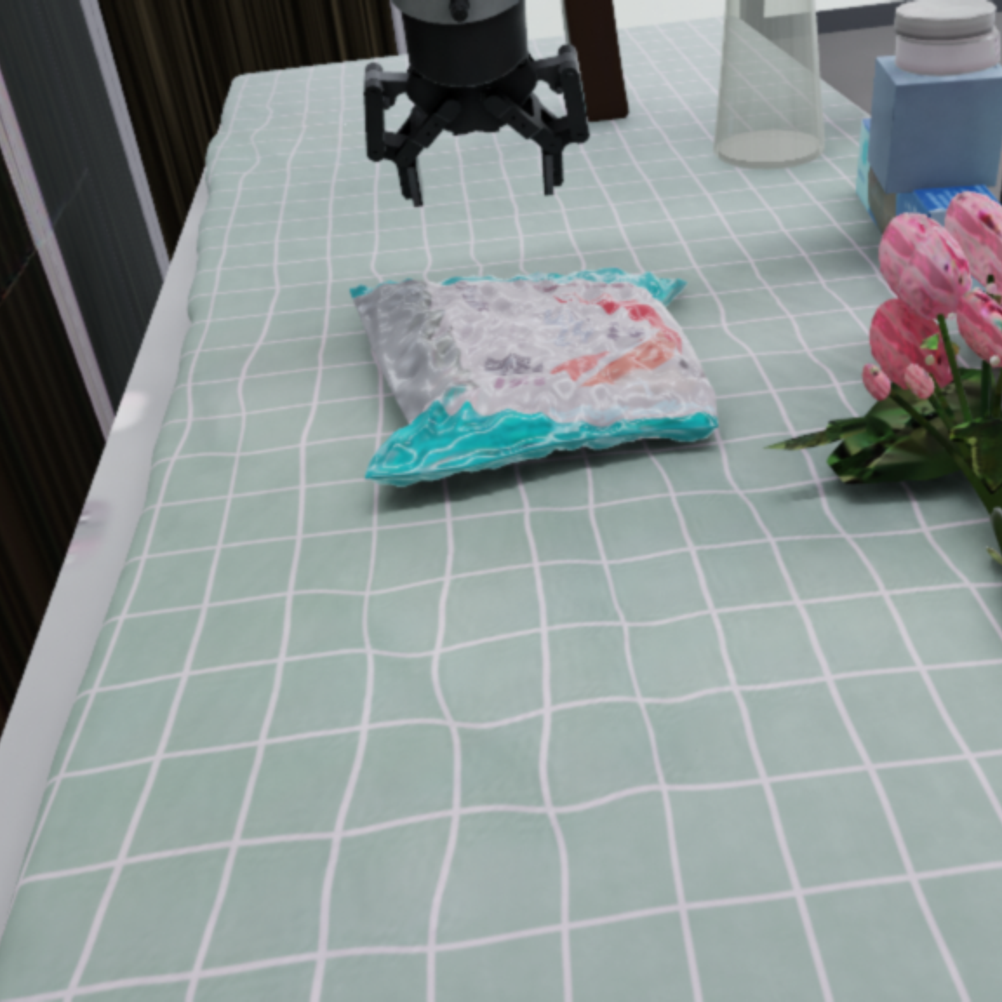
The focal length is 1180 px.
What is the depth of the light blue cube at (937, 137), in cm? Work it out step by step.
Actual span ≈ 7.1 cm
Edges: (933, 187), (943, 76)
Span in pixels = √((943 − 933)² + (187 − 76)²) = 111 px
Depth = focal length × actual span ÷ span in pixels = 1180 × 7.1 ÷ 111 = 75.5 cm
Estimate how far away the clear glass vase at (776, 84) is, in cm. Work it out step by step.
Actual span ≈ 8.5 cm
Edges: (718, 84), (820, 84)
Span in pixels = 820 − 718 = 102 px
Depth = focal length × actual span ÷ span in pixels = 1180 × 8.5 ÷ 102 = 98.3 cm
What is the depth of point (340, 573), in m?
0.59
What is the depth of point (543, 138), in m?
0.78
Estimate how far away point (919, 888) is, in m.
0.41
